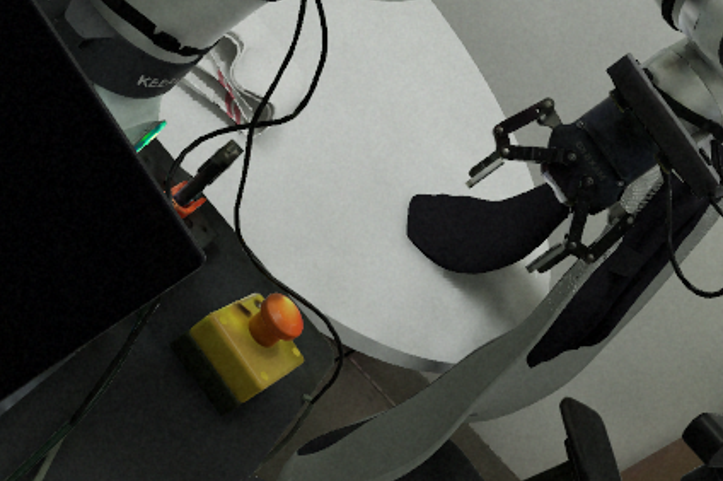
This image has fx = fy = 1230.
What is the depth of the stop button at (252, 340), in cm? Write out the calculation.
Actual span ≈ 9.9 cm
Opposite edges: (194, 379), (298, 310)
Span in pixels = √((298 - 194)² + (379 - 310)²) = 125 px
Depth = focal length · actual span / span in pixels = 1230 · 9.9 / 125 = 97.4 cm
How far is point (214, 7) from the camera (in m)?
0.808
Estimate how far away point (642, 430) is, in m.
2.598
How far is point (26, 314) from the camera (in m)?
0.461
